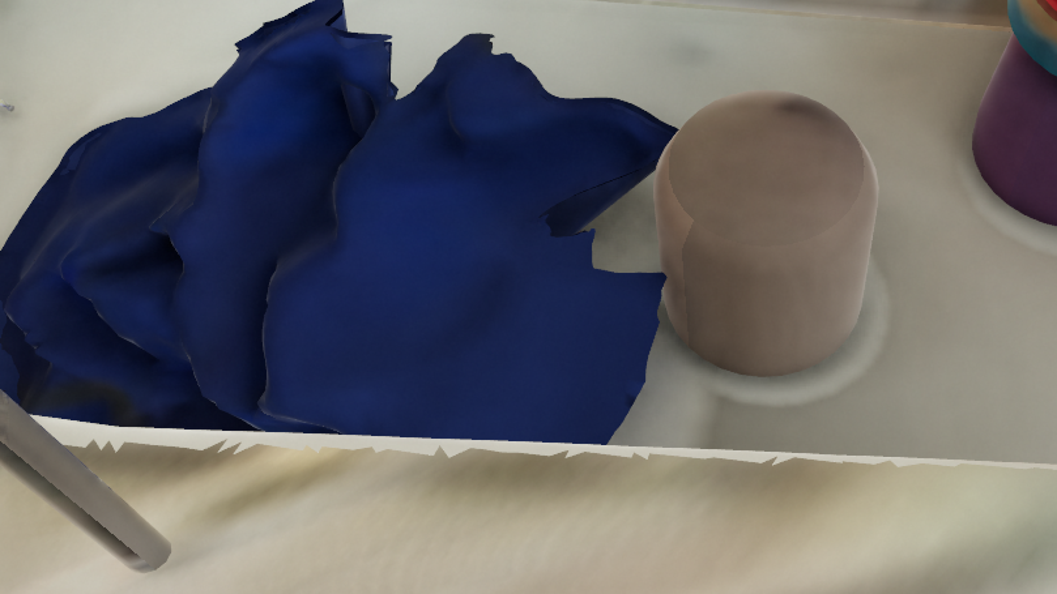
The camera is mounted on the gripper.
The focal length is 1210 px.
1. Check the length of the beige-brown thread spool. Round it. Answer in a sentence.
I'd put the beige-brown thread spool at 9 centimetres.
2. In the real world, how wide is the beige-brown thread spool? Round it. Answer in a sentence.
It's about 6 centimetres across.
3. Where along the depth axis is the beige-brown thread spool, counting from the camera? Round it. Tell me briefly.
About 35 centimetres from the camera.
